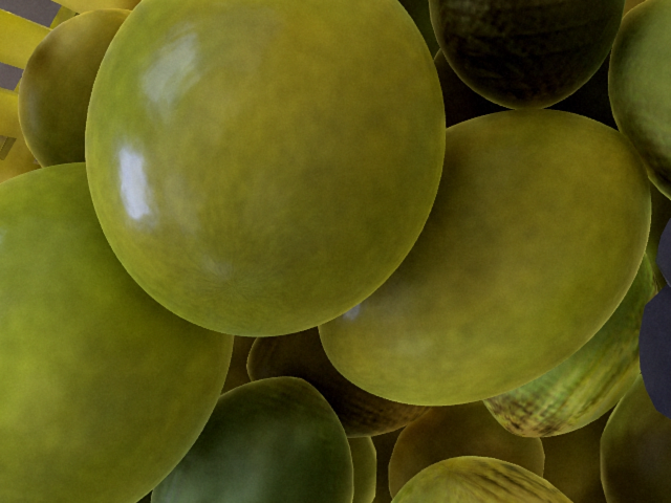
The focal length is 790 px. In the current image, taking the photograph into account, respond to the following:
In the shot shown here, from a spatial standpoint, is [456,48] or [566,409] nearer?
[456,48]

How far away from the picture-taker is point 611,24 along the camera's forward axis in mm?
141

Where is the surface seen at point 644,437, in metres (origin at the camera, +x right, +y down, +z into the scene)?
(0.065, 0.039, 0.166)

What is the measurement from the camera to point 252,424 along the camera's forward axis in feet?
0.532

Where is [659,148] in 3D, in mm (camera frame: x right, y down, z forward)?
(58, -18, 141)

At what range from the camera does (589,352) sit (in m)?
0.169

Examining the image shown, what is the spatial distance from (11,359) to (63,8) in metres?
0.105

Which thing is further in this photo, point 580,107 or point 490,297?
point 580,107

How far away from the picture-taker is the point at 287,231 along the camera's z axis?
93 mm

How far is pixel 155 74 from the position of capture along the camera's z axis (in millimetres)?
97

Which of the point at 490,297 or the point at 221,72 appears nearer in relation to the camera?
the point at 221,72

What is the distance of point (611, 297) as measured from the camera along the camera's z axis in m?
0.140

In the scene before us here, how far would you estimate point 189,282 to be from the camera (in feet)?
0.318

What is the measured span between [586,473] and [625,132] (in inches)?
3.98

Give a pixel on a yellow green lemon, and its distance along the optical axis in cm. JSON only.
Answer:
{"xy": [216, 125], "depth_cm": 9.2}

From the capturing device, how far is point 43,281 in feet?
0.391

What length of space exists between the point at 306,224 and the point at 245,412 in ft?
0.267

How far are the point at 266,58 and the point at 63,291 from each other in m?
0.050
